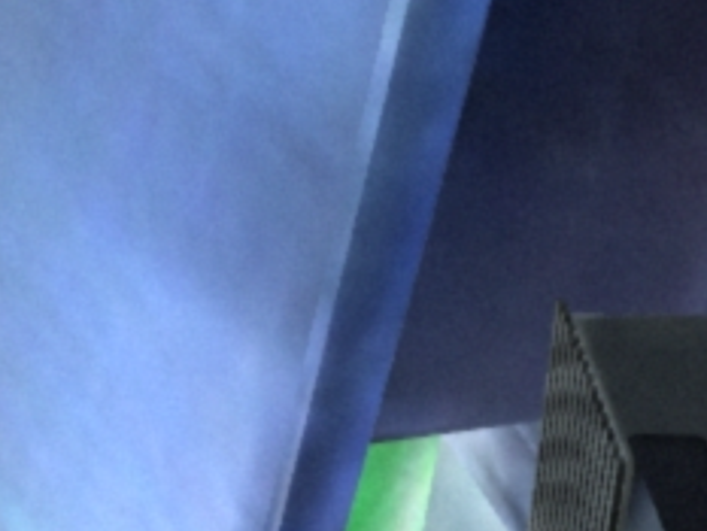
Input: Between the spot at pixel x=705, y=426 and the spot at pixel x=468, y=207, what's closest to the camera?
[1] the spot at pixel x=705, y=426 [2] the spot at pixel x=468, y=207
Output: [1] the spot at pixel x=705, y=426
Input: Quick one: depth of the spot at pixel x=499, y=80?
[1] 8.8cm [2] 2.8cm [3] 15.7cm [4] 4.9cm
Output: [3] 15.7cm
Input: Give the depth of the spot at pixel x=347, y=232 relative to the camera.
[1] 13.1cm [2] 7.1cm
Output: [1] 13.1cm
Input: How far away does the spot at pixel x=505, y=86 sit from the point where this was shot?
[1] 75.0cm [2] 15.7cm [3] 34.4cm
Output: [2] 15.7cm
Input: From the camera, how far is the spot at pixel x=323, y=219?
[1] 13.2cm [2] 19.3cm
Output: [1] 13.2cm
Input: How far into the scene is the spot at pixel x=19, y=480, counting from the camera?
[1] 17.5cm [2] 29.4cm [3] 49.2cm
Output: [1] 17.5cm
Input: I need the actual distance from the spot at pixel x=347, y=232 to the spot at pixel x=505, y=86, not the on-screen one.
[1] 1.6cm [2] 3.1cm
Output: [2] 3.1cm
